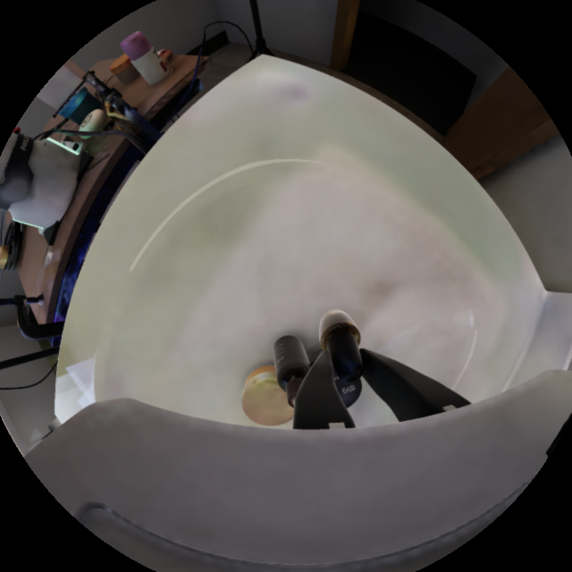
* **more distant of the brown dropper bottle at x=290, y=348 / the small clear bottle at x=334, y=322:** brown dropper bottle
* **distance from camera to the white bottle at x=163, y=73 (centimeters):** 18.6
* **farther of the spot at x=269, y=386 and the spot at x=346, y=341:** spot at x=269, y=386
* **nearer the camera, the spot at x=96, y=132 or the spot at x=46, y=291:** spot at x=96, y=132
